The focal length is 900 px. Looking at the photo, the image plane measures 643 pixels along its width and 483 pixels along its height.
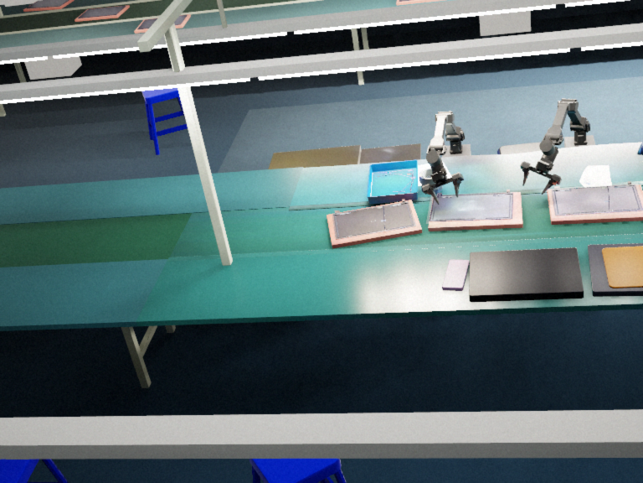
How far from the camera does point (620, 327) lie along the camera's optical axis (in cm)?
435.3

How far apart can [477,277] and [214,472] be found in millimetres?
1450

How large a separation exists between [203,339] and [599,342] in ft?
6.662

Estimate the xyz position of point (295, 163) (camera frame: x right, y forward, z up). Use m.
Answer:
(-0.147, 4.991, 0.431)

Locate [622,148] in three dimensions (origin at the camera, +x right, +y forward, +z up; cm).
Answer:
(145.3, 432.5, 44.7)

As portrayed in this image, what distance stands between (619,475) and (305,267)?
1532mm

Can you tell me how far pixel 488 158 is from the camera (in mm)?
4448

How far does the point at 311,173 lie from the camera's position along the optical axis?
15.130 feet

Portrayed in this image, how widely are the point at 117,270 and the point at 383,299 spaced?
4.227ft

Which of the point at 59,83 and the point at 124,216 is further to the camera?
the point at 124,216

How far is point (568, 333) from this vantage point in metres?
4.375

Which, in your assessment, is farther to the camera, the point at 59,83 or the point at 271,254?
the point at 271,254

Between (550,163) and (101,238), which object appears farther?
(101,238)

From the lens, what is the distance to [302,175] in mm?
4604

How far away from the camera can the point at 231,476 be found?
3.912 meters

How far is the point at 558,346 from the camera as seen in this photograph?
14.119ft

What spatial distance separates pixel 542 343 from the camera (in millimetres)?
4343

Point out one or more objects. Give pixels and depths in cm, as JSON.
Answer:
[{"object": "flat black box", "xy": [513, 283], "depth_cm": 348.6}, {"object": "flat rectangular panel", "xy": [625, 199], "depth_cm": 390.2}, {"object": "orange tray", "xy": [506, 224], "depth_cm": 388.2}]
